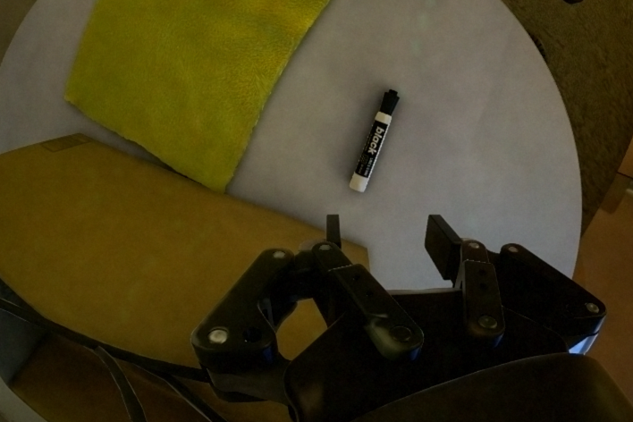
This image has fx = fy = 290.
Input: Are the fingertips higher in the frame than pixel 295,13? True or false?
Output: False.
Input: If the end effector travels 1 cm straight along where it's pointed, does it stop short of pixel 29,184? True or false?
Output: True
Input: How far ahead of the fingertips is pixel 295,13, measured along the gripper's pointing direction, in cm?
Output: 17.9 cm along the approach axis.
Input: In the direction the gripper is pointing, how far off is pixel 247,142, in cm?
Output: 18.0 cm.
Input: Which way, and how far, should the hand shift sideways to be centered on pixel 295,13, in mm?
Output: Just about 69 mm to the left.
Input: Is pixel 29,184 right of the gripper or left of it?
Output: Left, as far as I can tell.
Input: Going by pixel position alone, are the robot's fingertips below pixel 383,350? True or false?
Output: False.
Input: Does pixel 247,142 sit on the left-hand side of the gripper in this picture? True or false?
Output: True
